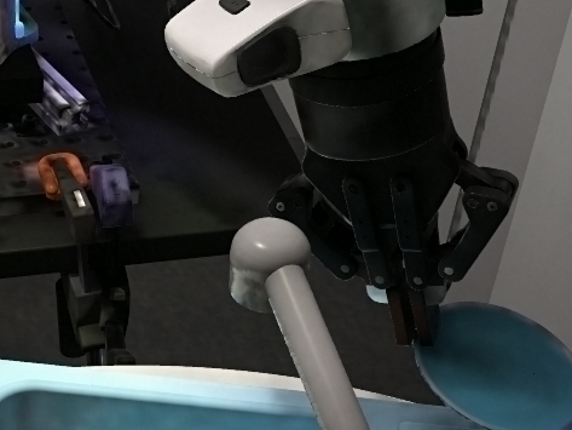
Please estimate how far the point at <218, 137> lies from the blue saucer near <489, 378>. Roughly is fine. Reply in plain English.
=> Just about 0.5 metres.
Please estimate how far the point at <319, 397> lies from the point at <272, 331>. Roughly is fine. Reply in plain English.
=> Just about 2.1 metres.
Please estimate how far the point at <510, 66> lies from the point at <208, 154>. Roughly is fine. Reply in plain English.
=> Just about 1.2 metres.
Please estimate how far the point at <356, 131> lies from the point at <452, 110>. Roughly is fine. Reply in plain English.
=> Just about 1.8 metres.
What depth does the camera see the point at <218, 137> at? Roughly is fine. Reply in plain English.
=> I'd estimate 1.2 metres.
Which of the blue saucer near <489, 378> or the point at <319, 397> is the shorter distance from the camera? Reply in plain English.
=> I'd say the point at <319, 397>.
